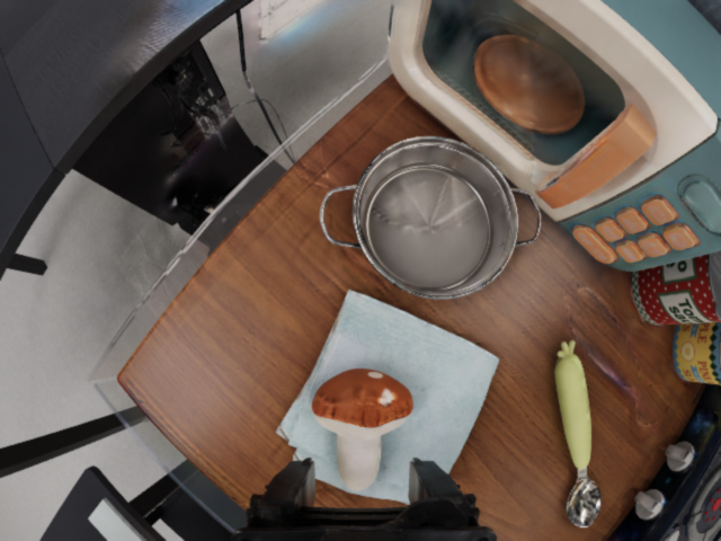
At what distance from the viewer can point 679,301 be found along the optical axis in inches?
6.95

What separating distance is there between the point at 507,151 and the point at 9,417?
171.8 cm

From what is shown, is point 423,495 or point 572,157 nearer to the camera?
point 423,495

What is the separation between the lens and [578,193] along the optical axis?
166 millimetres

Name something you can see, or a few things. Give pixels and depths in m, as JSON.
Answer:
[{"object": "silver metal pot", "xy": [430, 224], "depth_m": 0.232}, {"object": "spoon", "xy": [586, 508], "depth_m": 0.195}]

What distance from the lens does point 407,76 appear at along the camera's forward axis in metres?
0.22

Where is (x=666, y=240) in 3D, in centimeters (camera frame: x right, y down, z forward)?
(17.6, -1.7, 15.3)

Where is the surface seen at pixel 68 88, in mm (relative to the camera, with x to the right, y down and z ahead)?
(-243, -151, 200)

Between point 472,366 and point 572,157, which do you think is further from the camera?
point 472,366

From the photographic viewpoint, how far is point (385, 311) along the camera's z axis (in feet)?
0.72

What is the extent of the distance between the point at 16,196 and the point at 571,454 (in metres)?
0.47

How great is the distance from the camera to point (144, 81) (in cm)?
21.1

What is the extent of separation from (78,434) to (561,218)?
0.93 meters

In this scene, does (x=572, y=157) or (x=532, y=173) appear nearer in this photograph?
(x=572, y=157)

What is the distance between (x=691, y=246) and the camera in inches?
5.33

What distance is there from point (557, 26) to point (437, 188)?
0.448 ft

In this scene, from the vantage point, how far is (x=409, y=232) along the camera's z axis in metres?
0.23

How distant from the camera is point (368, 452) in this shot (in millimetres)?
179
